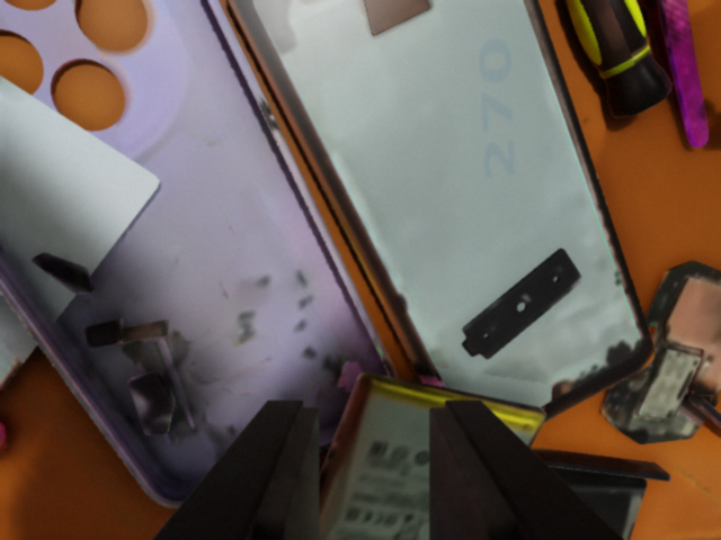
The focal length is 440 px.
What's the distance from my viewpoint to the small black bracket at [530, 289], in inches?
About 5.7 inches.
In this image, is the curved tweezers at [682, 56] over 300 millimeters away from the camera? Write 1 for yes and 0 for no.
0
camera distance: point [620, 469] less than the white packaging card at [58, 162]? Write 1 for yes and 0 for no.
0
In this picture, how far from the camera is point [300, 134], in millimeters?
Point [300, 134] sits about 126 millimeters away.
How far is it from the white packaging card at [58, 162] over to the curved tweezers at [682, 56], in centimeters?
19.2 centimeters
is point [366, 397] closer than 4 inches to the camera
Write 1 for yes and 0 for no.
0
